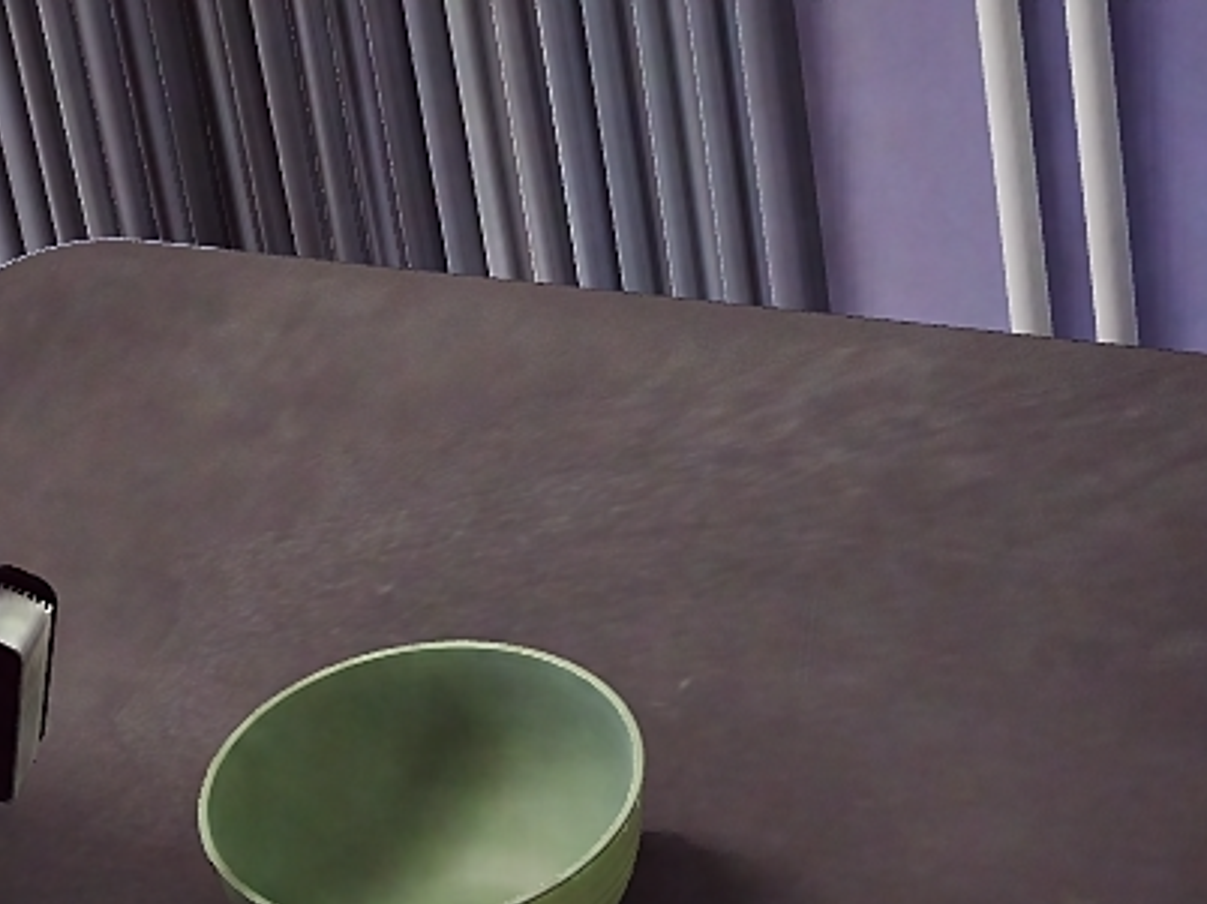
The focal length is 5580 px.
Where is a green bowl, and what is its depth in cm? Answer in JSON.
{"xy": [475, 884], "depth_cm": 188.2}
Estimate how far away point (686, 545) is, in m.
2.016
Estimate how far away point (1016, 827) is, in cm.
186.7
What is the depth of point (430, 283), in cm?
217.3
